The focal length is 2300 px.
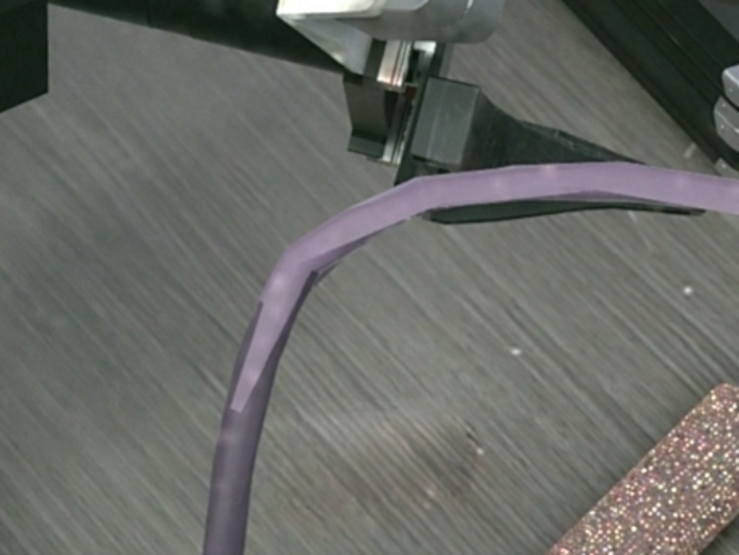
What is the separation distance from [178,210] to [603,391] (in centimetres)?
19.3

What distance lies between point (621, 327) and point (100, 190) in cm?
22.3

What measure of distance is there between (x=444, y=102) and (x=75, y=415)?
37.6cm

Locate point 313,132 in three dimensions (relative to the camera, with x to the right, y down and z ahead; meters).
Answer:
(-0.023, -0.060, 0.961)

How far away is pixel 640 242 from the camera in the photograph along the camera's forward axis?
3.021 ft

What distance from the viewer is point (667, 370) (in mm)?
890

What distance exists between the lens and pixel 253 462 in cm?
36.1

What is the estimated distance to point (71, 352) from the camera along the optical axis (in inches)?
36.06

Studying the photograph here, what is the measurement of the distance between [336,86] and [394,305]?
11.0 cm

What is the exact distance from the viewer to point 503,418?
0.885m

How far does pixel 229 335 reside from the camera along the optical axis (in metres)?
0.914

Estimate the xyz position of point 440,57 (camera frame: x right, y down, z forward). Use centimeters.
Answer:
(1.9, -5.9, 61.5)

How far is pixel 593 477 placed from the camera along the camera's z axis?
2.850ft

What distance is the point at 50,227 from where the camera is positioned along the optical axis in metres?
0.947

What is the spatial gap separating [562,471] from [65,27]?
0.301 m

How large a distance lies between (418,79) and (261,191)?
12.23 inches

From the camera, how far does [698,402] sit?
882 millimetres

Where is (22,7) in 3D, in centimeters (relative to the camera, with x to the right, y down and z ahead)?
(-8.5, -6.6, 57.3)
